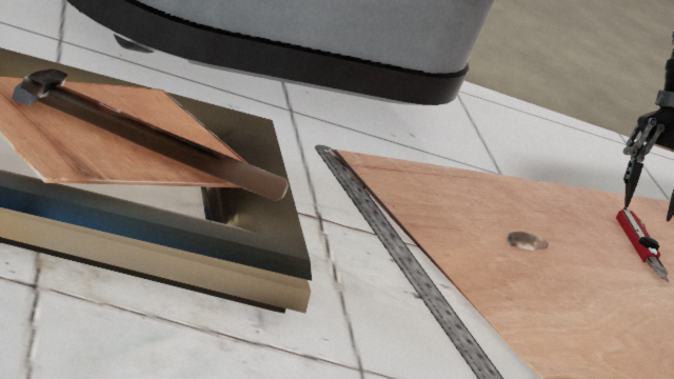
From the camera, how far is the hammer at (214, 161)?
=> Around 138 cm.
Give the depth of the surface at (283, 170) relative to the camera.
=> Around 150 cm.
How much distance separates the camera from the pebble at (520, 238)?
=> Around 172 cm.
